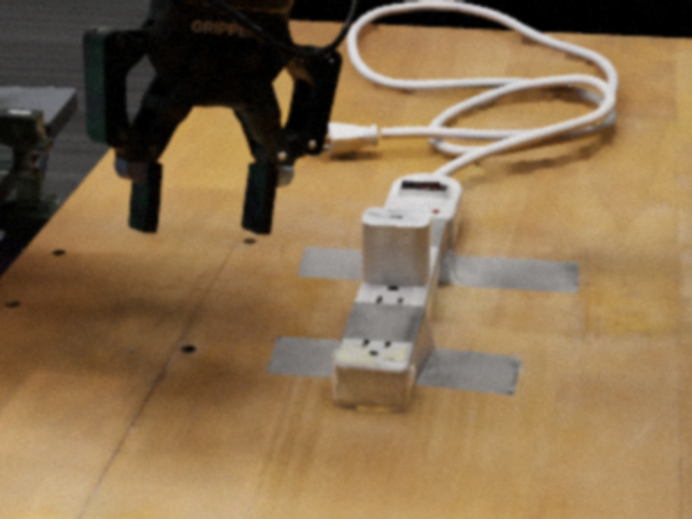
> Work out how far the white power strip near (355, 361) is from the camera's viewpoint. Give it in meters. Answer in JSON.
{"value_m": 0.90}
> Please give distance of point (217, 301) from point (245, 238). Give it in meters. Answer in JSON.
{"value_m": 0.10}
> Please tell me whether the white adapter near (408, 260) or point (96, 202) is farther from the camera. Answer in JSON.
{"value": "point (96, 202)"}
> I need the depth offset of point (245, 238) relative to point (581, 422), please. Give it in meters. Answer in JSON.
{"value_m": 0.23}
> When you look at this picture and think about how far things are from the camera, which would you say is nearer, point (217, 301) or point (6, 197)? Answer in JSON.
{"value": "point (217, 301)"}
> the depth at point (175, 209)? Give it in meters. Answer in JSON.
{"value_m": 1.16}
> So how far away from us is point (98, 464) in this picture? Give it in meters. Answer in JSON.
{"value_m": 0.86}
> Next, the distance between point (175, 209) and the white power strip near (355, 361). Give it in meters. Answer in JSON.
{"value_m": 0.31}
